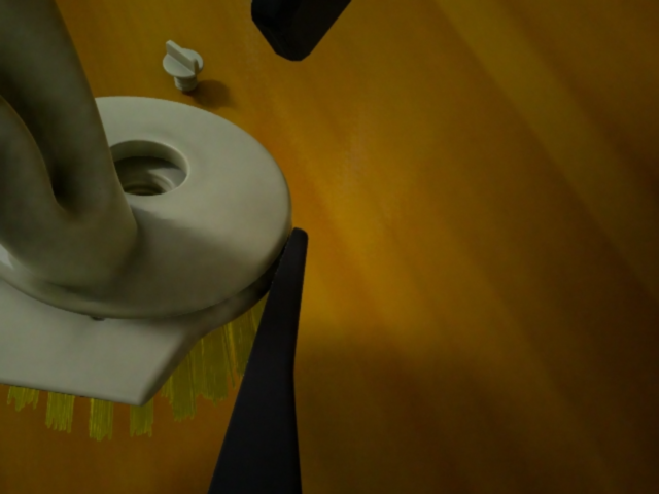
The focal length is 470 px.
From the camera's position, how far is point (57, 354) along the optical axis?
0.075 meters

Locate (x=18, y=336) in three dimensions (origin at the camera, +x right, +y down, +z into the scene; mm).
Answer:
(-50, 14, 75)

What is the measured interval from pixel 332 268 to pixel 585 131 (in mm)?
189

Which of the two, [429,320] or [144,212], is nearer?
[144,212]

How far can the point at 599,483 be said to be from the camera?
200 millimetres

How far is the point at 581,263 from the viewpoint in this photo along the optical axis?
0.811 ft

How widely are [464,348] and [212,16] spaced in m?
0.237

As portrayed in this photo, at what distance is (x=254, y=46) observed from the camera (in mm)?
277

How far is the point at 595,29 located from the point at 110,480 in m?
0.399

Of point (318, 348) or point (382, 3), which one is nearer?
point (318, 348)

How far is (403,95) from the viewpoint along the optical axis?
279 mm

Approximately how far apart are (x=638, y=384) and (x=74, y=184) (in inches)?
9.91

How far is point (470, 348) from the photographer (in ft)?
0.712

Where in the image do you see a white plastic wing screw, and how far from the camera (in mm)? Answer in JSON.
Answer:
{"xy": [183, 76], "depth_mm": 238}

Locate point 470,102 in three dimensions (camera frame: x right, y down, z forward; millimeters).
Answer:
(85, -88, 285)

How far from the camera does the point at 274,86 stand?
0.872ft

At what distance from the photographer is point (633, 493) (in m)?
0.201

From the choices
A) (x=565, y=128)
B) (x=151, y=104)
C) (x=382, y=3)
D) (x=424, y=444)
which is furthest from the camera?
(x=382, y=3)
